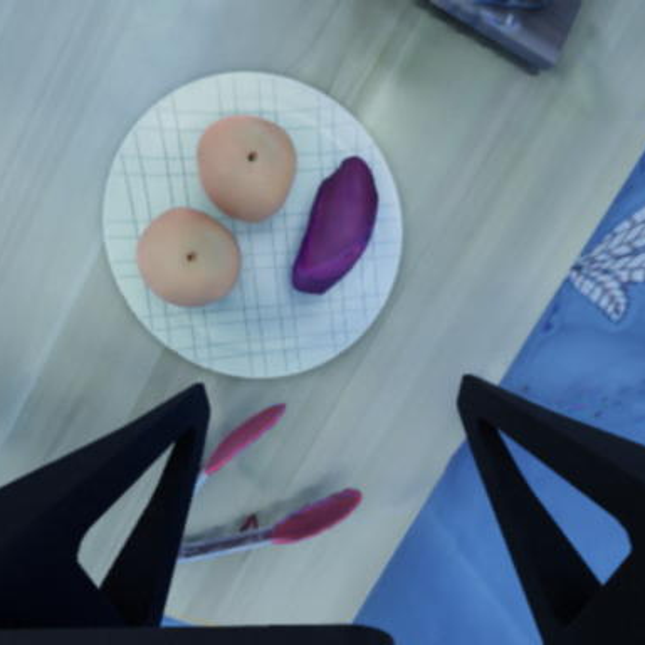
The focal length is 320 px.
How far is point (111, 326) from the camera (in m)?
0.283
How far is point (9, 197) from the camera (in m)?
0.255
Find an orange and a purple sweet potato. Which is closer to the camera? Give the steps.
Orange: pixel (242, 150), depth ≈ 21.7 cm
Purple sweet potato: pixel (338, 239), depth ≈ 24.8 cm
Depths: 21.7 < 24.8
Answer: orange
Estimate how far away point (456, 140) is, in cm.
30.0
